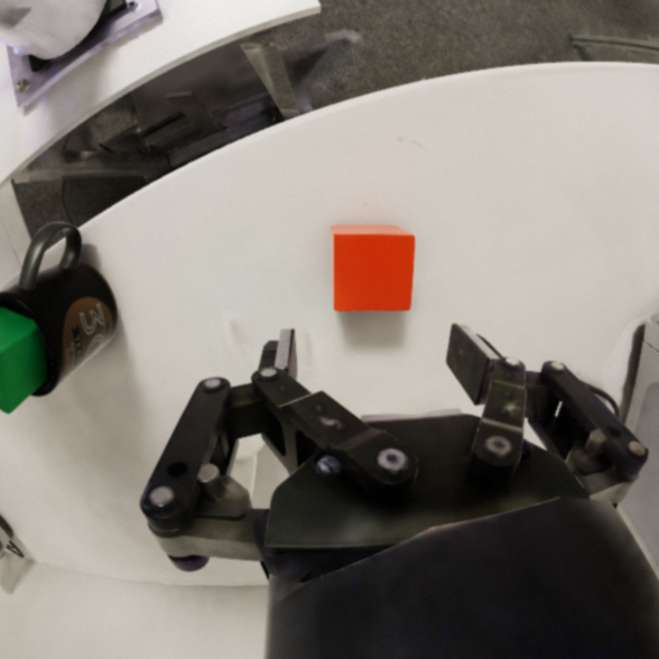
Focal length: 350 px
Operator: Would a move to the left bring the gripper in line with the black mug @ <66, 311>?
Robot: yep
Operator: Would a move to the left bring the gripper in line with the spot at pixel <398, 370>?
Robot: nope
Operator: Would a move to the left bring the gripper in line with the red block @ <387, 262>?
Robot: nope
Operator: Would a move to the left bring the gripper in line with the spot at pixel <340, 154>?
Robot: yep
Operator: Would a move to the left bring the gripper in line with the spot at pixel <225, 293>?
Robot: yep
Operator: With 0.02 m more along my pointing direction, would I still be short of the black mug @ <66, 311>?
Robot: yep
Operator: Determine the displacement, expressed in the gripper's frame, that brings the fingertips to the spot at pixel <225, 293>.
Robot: left 0.098 m, down 0.013 m, forward 0.103 m
